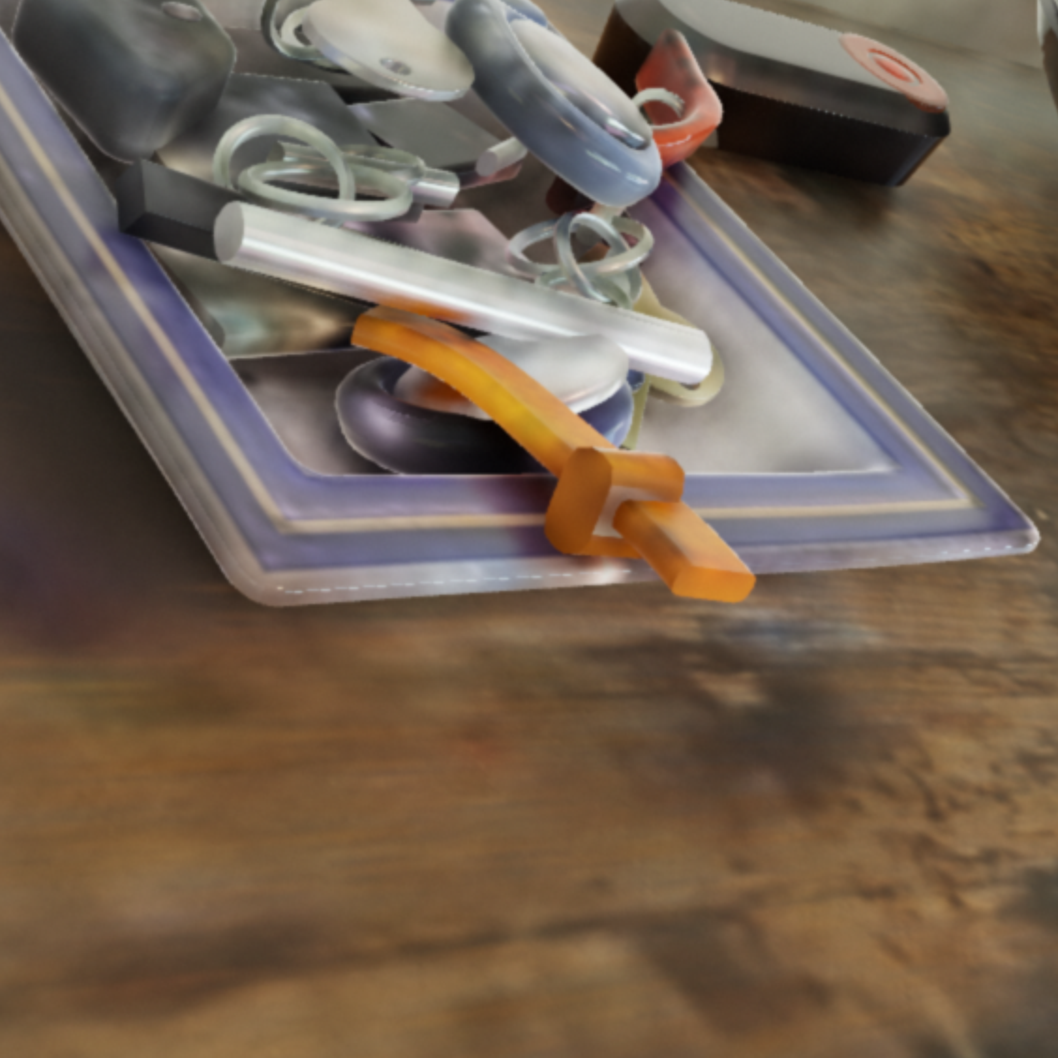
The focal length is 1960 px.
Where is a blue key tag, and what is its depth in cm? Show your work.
Pixel: (490, 25)
Edges: (454, 0), (649, 195)
Size in pixels = √((649 - 454)² + (195 - 0)²) = 276 px
True size ≈ 3.9 cm
Distance = focal length × true size / size in pixels = 1960 × 3.9 / 276 = 27.7 cm
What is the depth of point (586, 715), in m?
0.249
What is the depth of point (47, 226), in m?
0.231
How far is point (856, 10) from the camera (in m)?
0.578
